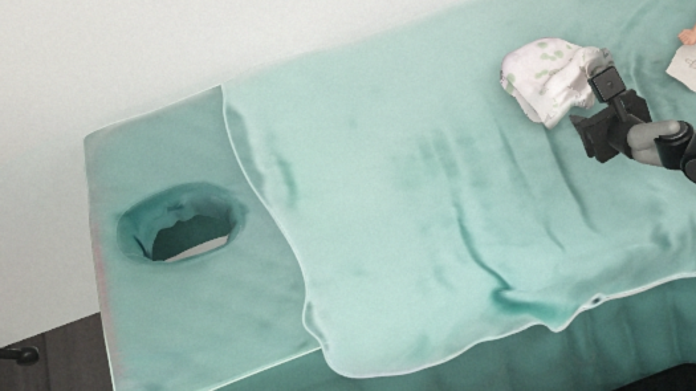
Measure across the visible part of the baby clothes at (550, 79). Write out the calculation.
Real size ≈ 18.2 cm
Edges: (515, 98), (608, 49)
Apparent size = sqrt((608 - 515)^2 + (98 - 49)^2) = 105 px
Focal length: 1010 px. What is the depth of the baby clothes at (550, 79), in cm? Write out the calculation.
Depth = focal length * real size / apparent size = 1010 * 18.2 / 105 = 175.1 cm
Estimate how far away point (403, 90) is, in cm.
179.7
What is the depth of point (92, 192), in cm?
179.4
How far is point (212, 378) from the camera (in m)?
1.554
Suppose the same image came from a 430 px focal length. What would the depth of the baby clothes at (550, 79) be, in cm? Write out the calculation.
Depth = focal length * real size / apparent size = 430 * 18.2 / 105 = 74.5 cm
